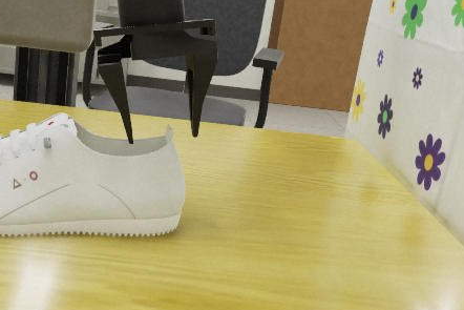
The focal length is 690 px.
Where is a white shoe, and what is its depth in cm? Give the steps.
Pixel: (76, 193)
Edge pixels: (31, 123), (31, 233)
Size in the image = 233 - 123 = 110 px
True size ≈ 9.7 cm
Depth = focal length × true size / size in the image = 690 × 9.7 / 110 = 60.8 cm
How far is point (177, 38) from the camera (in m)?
0.571
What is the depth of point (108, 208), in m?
0.591
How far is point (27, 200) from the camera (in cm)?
57.5
